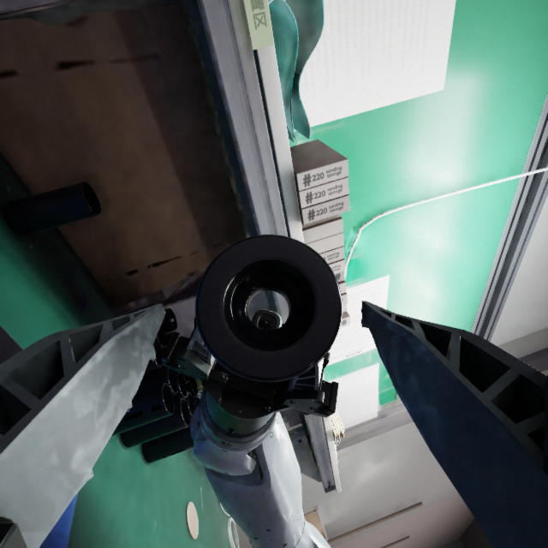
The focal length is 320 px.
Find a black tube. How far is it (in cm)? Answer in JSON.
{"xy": [73, 205], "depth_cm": 44.9}
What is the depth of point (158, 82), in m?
0.494
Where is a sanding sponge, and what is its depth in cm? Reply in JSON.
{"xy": [315, 171], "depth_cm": 38.0}
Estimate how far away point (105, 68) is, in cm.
46.3
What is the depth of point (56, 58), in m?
0.440
